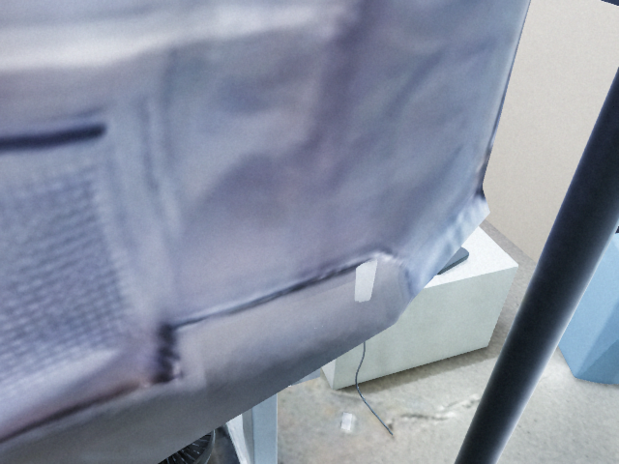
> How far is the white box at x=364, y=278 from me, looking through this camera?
The white box at x=364, y=278 lies at roughly 0.33 m from the camera.
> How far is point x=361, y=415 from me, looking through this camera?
Point x=361, y=415 lies at roughly 1.27 m from the camera.
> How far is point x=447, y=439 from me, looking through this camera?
Point x=447, y=439 lies at roughly 1.23 m from the camera.
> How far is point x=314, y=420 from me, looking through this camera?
Point x=314, y=420 lies at roughly 1.25 m from the camera.
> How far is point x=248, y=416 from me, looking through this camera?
Point x=248, y=416 lies at roughly 0.96 m from the camera.
